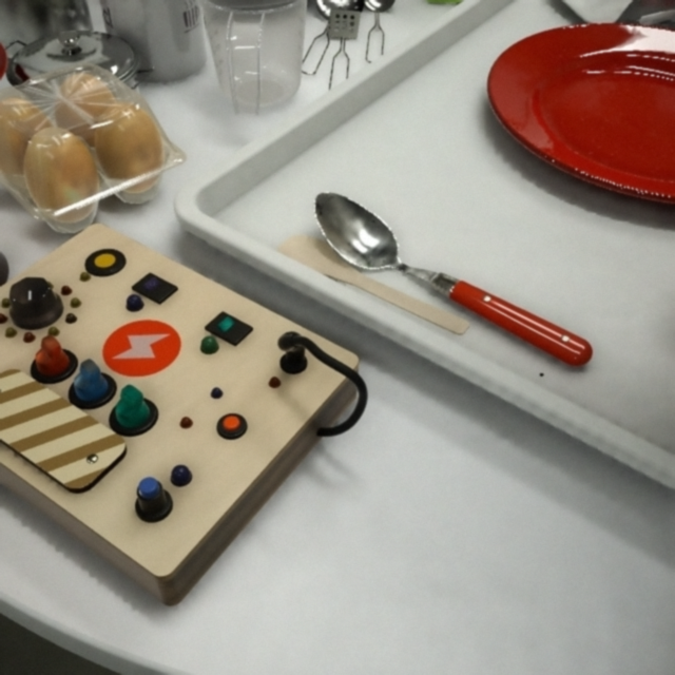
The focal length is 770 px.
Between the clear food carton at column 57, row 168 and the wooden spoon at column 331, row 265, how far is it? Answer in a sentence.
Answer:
My estimate is 17.4cm.
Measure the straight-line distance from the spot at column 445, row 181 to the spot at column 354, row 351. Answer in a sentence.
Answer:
That's roughly 17.2cm.
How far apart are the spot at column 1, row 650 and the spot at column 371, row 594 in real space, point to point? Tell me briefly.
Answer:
Looks like 89.7cm.
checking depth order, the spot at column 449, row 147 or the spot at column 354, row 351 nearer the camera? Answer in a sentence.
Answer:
The nearer one is the spot at column 354, row 351.
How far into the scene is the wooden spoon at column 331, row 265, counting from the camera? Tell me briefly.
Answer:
Looks like 47.7cm.
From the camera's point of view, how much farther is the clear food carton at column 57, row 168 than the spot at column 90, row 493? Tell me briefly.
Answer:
12.0cm, approximately.
